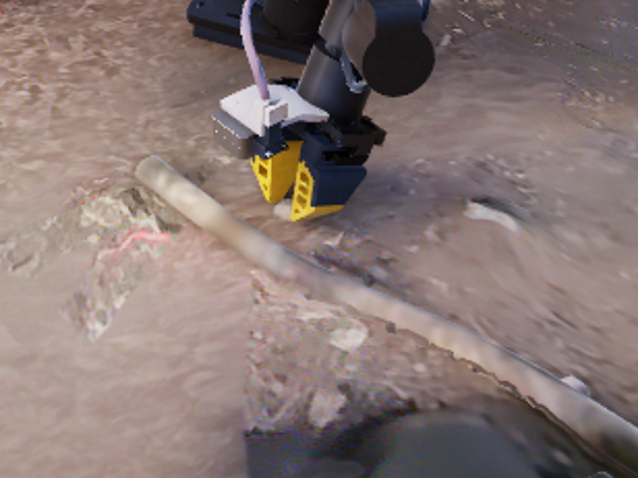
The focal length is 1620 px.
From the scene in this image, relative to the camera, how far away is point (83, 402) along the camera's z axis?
1.216 m

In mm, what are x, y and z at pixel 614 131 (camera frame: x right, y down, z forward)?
(267, -97, 1461)

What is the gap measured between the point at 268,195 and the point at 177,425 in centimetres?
23.8

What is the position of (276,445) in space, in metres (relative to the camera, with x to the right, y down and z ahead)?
(-0.030, 0.149, 1.164)

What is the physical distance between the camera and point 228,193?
1.371 metres

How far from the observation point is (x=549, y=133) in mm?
1452

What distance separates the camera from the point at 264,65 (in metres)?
1.503

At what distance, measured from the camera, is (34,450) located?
1187 millimetres

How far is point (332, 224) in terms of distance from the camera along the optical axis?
1335mm

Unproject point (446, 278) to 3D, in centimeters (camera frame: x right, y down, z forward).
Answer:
(10.1, 3.1, 128.1)

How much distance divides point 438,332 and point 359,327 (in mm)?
62

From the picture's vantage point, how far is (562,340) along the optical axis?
1.244 meters

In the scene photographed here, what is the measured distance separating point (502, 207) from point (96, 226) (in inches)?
13.19

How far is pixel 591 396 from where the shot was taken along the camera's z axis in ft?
3.911

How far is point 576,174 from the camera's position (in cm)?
140.4
